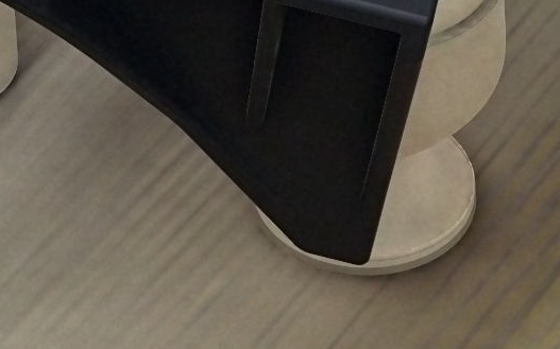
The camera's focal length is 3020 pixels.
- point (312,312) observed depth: 0.54 m
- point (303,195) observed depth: 0.50 m
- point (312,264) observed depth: 0.55 m
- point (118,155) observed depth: 0.57 m
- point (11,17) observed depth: 0.58 m
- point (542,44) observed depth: 0.60 m
